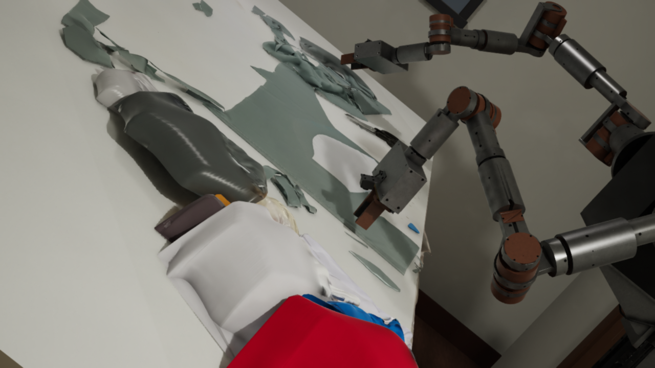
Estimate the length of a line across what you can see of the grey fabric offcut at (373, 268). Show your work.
True size ≈ 11.1 cm
Endpoints: (353, 252), (400, 291)
Size in pixels = √((400 - 353)² + (291 - 252)²) = 61 px
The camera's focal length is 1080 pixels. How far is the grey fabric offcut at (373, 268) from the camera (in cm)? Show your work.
Distance = focal length · true size / size in pixels = 1080 · 11.1 / 61 = 196.5 cm
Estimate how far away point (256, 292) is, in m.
1.360
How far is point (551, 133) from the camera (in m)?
4.476
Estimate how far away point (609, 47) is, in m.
4.361
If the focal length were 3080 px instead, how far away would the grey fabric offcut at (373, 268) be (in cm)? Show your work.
Distance = focal length · true size / size in pixels = 3080 · 11.1 / 61 = 560.5 cm
